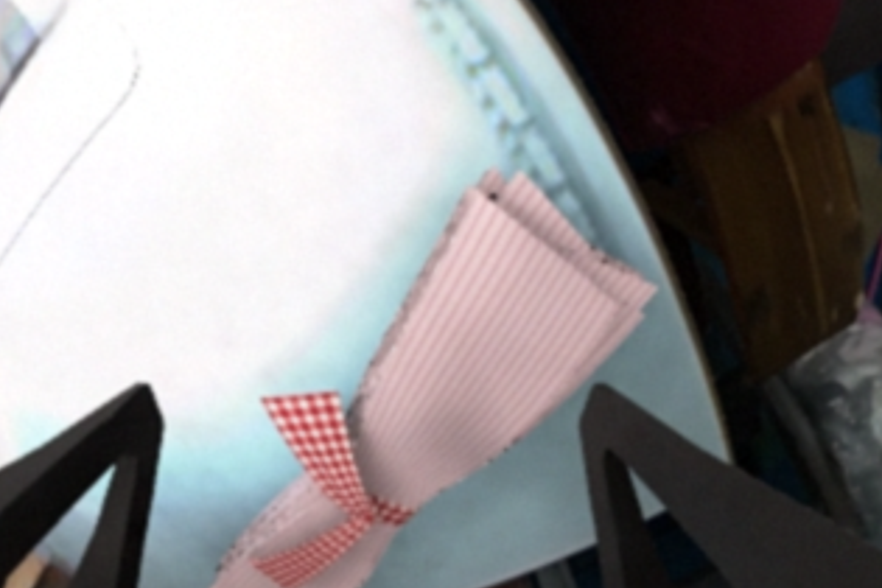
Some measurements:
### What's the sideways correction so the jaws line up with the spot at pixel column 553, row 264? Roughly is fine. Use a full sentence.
The side offset from the fingertips to the spot at pixel column 553, row 264 works out to 5 centimetres to the right.

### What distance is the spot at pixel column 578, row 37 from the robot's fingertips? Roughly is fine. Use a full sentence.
The distance separating the spot at pixel column 578, row 37 from the fingertips is 41 centimetres.

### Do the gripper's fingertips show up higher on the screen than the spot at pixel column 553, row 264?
No.

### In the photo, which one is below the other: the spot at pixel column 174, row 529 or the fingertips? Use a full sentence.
In the photo, the spot at pixel column 174, row 529 is below the fingertips.

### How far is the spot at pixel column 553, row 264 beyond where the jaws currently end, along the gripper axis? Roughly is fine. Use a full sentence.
The along-axis distance from the fingertips to the spot at pixel column 553, row 264 works out to 5 centimetres.

